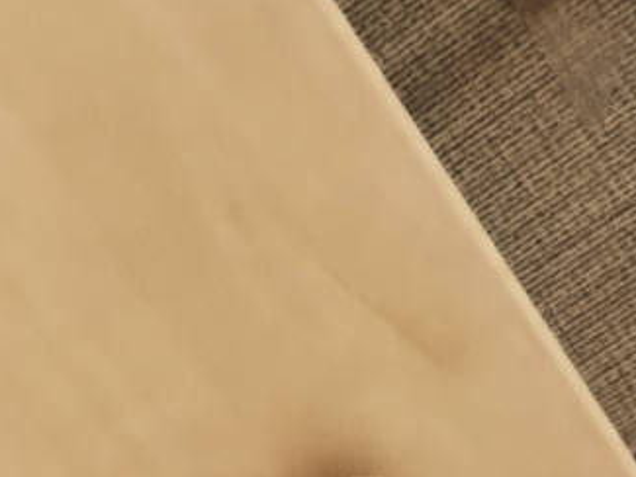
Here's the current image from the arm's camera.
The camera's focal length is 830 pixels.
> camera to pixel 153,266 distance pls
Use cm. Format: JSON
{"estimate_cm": 12.6}
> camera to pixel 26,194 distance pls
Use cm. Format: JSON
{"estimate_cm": 12.5}
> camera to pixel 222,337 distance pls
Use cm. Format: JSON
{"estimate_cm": 12.7}
